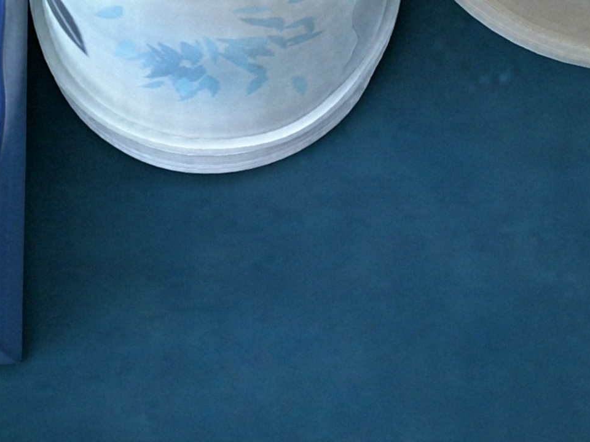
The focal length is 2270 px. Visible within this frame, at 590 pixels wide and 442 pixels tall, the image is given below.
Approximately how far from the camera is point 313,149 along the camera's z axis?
0.45 m

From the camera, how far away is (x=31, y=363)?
443mm

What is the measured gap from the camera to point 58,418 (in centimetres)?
44.1

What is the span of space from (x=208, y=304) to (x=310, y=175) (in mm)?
33

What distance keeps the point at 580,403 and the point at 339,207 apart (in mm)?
61

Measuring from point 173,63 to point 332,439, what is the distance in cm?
9.2

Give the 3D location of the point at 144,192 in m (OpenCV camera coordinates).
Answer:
(-0.030, -0.006, 0.449)

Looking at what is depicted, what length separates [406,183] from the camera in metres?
0.45

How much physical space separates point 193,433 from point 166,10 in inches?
4.24

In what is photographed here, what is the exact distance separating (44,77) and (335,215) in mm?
64

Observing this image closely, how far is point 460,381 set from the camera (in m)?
0.44

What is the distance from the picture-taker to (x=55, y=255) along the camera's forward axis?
1.465ft

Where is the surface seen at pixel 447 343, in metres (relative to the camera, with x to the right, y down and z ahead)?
(0.030, 0.024, 0.444)

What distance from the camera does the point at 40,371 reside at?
443 millimetres

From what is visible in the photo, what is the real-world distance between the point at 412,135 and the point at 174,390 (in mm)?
69

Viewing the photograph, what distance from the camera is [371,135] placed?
451 mm

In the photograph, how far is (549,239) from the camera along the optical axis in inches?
17.63

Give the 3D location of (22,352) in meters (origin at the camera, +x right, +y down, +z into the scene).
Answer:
(-0.053, 0.026, 0.443)
